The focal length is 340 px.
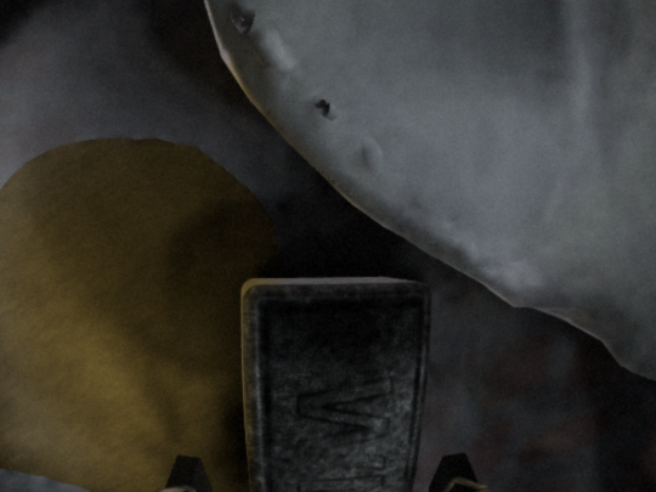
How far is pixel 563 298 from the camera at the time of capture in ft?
0.15

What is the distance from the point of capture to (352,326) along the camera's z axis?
0.08 m

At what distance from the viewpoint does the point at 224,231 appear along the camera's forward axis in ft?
0.36

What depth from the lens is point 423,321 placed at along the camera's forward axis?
85 mm

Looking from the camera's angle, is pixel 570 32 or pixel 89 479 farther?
pixel 89 479

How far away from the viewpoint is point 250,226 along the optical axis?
11.3 centimetres

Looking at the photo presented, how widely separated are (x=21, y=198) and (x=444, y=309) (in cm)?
16.2

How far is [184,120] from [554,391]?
6.67 inches

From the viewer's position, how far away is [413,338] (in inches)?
3.31

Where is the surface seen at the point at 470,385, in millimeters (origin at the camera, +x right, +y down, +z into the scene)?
(62, 60, 129)

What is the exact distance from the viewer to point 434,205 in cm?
3.7

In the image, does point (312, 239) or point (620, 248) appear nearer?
point (620, 248)

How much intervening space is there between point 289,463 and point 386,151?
7.9cm

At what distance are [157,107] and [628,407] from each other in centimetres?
19.8

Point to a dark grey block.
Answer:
(322, 334)

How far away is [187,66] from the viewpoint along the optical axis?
100 millimetres

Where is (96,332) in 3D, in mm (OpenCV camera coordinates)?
(-73, 28, 88)
